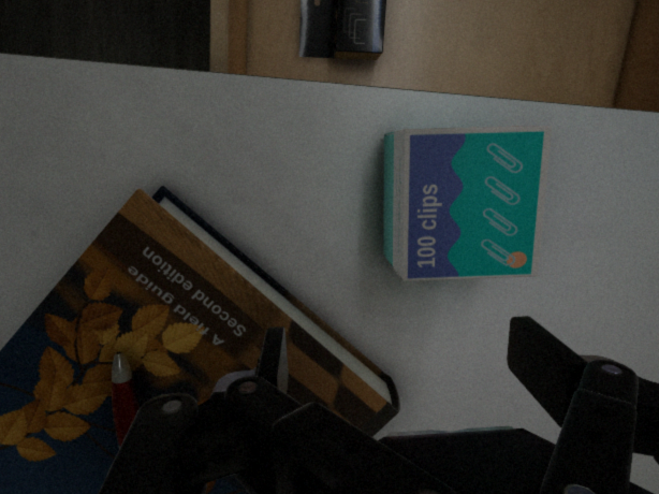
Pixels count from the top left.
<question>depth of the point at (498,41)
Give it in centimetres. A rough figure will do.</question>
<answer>approx. 38 centimetres</answer>
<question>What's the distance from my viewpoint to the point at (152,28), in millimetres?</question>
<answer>approx. 1011 millimetres</answer>
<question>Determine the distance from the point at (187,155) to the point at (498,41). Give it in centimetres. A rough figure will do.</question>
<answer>approx. 31 centimetres</answer>
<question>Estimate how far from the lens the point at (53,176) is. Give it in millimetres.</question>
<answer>approx. 243 millimetres</answer>
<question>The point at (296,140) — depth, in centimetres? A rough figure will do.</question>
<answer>approx. 24 centimetres</answer>
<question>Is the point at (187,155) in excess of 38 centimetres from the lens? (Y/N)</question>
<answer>N</answer>
